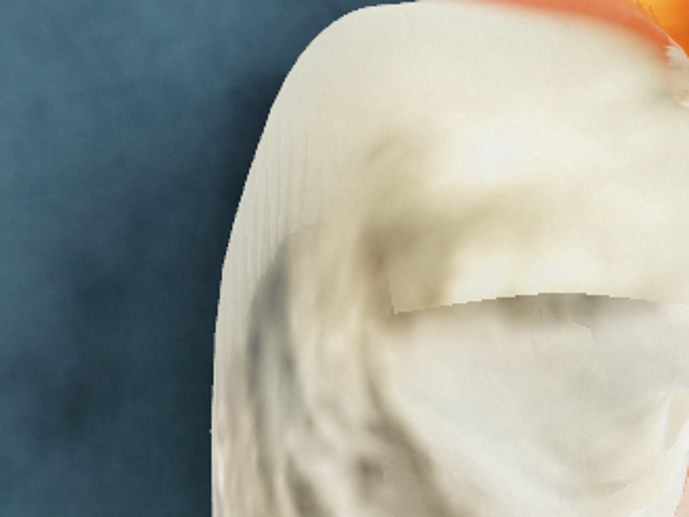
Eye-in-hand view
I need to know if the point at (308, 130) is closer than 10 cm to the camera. no
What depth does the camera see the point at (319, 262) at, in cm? 13.4
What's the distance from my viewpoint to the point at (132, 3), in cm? 17.3
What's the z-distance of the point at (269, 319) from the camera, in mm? 144
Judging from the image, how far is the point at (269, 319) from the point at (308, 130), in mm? 16
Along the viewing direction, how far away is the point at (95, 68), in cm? 17.3
